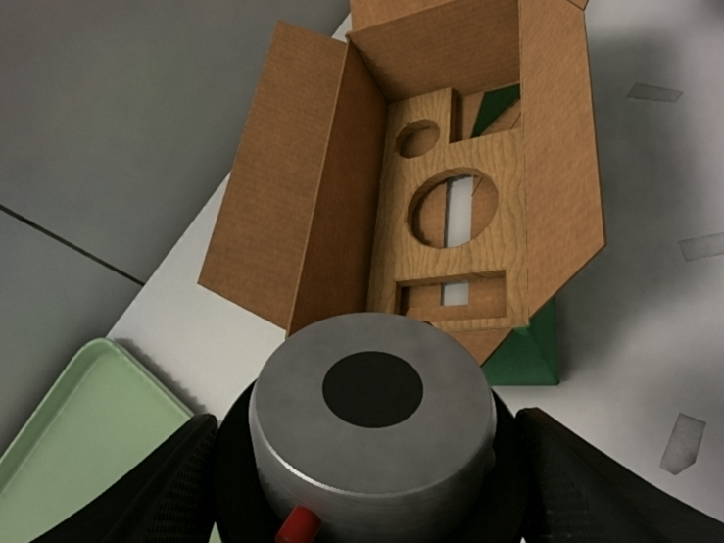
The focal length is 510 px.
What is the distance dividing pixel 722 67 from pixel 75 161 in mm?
475

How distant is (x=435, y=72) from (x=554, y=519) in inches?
14.12

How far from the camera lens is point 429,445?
0.081m

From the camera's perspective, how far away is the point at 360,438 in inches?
3.24

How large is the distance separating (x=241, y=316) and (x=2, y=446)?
260 millimetres

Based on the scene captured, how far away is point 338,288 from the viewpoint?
1.054 feet

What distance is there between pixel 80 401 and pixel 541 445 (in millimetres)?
468

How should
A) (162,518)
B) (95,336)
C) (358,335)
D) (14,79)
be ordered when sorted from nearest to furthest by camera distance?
(162,518) < (358,335) < (14,79) < (95,336)

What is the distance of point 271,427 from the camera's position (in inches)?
3.30

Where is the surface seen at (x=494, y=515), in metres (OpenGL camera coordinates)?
(0.023, -0.042, -0.089)

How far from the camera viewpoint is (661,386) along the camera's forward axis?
26.3 centimetres

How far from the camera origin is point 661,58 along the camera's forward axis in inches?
13.73

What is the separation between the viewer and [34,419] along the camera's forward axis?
453 mm

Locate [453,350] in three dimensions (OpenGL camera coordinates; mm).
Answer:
(18, -15, -99)

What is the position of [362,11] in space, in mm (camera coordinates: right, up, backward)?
(1, 182, -358)

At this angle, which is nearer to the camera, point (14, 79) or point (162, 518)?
point (162, 518)

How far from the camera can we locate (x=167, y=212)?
1.621ft

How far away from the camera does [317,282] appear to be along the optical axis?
30.0 centimetres

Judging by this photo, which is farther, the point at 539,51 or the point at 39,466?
the point at 39,466

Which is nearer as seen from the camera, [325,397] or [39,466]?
[325,397]

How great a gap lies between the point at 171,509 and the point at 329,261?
0.237 meters

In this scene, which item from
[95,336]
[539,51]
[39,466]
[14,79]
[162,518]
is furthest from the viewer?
[95,336]

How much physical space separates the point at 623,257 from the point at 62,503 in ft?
1.488
